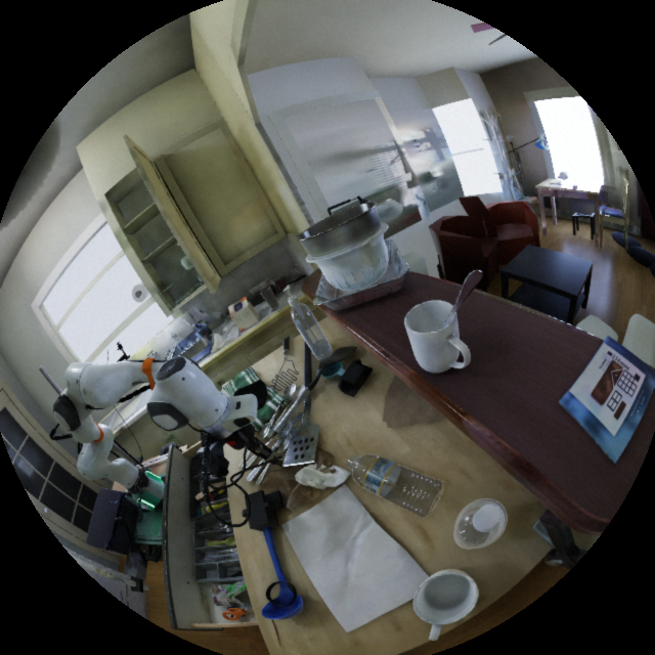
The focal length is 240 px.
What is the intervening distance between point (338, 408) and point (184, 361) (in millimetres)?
397

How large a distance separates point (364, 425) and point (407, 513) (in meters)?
0.24

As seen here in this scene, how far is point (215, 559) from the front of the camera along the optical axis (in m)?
0.44

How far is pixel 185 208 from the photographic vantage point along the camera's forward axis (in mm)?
1124

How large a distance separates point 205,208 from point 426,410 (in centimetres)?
149.8

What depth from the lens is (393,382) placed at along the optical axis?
0.58 metres

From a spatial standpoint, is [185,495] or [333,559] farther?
[185,495]

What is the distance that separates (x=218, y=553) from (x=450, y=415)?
0.83m

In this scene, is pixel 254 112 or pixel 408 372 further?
pixel 254 112

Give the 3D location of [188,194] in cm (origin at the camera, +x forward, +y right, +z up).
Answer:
(110.4, -83.9, 80.2)

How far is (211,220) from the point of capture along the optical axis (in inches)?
48.03

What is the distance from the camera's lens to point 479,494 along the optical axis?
10.94 inches

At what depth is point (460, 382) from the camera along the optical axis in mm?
323

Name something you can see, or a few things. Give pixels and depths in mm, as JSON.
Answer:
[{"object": "open drawer", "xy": [175, 472], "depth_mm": 715}, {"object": "white mug", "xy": [434, 349], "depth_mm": 315}, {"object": "white paper sheet", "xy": [364, 561], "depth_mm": 260}, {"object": "open cabinet door", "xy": [133, 153], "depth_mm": 597}]

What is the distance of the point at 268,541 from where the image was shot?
0.33m

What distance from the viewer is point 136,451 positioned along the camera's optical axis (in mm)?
1263

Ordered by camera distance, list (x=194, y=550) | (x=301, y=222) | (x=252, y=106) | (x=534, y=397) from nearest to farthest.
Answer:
(x=534, y=397) → (x=194, y=550) → (x=252, y=106) → (x=301, y=222)

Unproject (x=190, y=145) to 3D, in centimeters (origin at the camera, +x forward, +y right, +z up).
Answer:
(97.7, -83.9, 111.6)
